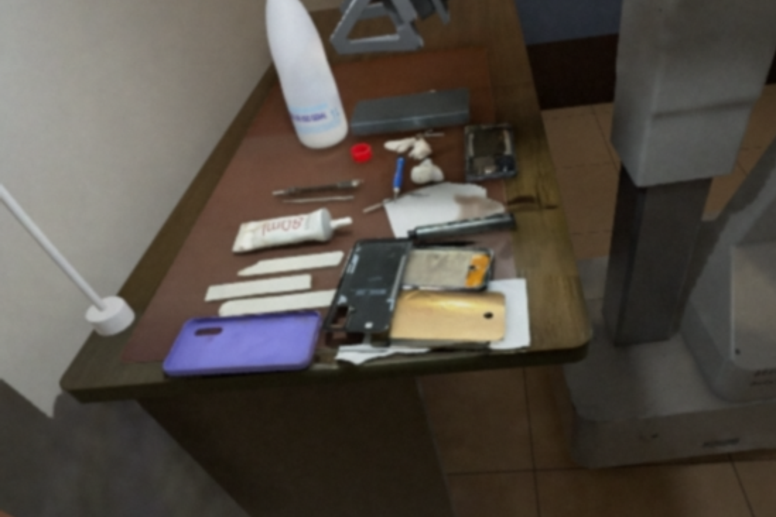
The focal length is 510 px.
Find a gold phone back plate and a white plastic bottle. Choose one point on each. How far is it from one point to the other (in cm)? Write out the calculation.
Gold phone back plate: at (409, 321), depth ≈ 53.9 cm
White plastic bottle: at (307, 100), depth ≈ 79.1 cm
Gap across the image ≈ 38.9 cm
Depth gap = 79.1 - 53.9 = 25.2 cm
Straight-line distance = sqrt(gap across the image^2 + depth gap^2) = sqrt(38.9^2 + 25.2^2) = 46.3 cm
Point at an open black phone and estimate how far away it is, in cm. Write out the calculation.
Pixel: (485, 165)
Edge pixels: (465, 154), (514, 149)
Size in pixels = sqrt((514 - 465)^2 + (154 - 149)^2) = 49 px
Physical size ≈ 7.4 cm
Distance = focal length * physical size / size in pixels = 510 * 7.4 / 49 = 77.0 cm
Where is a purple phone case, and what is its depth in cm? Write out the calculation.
Pixel: (262, 338)
Edge pixels: (172, 346), (316, 339)
Size in pixels = sqrt((316 - 172)^2 + (346 - 339)^2) = 144 px
Physical size ≈ 16.3 cm
Distance = focal length * physical size / size in pixels = 510 * 16.3 / 144 = 57.7 cm
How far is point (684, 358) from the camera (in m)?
1.095
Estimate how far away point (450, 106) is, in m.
0.844
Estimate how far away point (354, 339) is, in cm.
54.7
